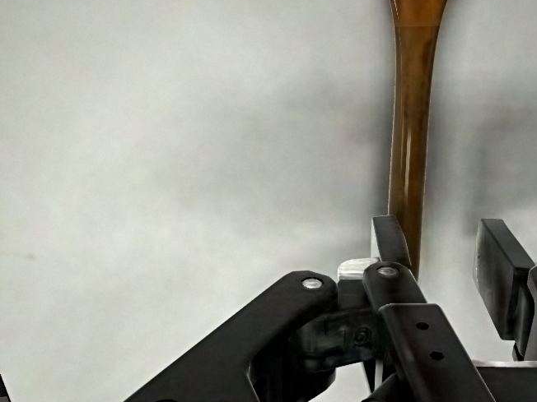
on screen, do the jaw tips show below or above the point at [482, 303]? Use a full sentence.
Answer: In the frame, the jaw tips are above the point at [482, 303].
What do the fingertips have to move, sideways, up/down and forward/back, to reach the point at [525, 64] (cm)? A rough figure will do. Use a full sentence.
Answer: Reaching the point at [525, 64] means the fingers travel 3 centimetres right, 5 centimetres up and 2 centimetres forward.
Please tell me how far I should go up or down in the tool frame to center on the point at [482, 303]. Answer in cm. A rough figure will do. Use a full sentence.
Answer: The up/down offset of the point at [482, 303] from the tool axis, in the gripper's frame, is 3 centimetres down.
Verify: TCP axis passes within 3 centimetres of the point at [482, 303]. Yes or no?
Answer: no
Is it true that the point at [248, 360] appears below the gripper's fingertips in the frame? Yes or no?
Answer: Yes.
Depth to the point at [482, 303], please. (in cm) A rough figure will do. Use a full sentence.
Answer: From the viewpoint of this photo, the point at [482, 303] is 20 centimetres away.
